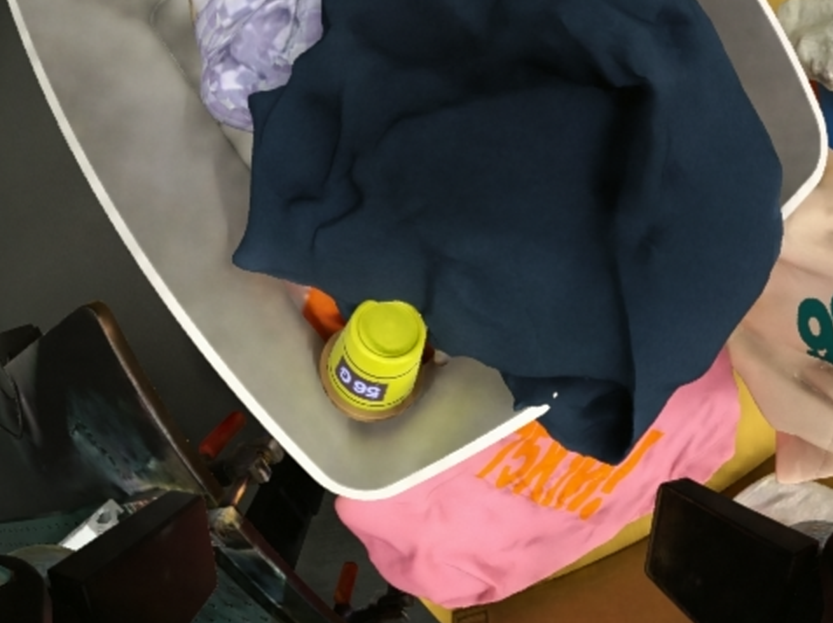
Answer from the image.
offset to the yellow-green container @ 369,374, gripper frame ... left by 2.2 cm; up by 2.0 cm; forward by 10.2 cm
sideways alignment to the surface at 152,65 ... left by 18.8 cm
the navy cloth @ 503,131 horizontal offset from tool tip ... right by 2.6 cm
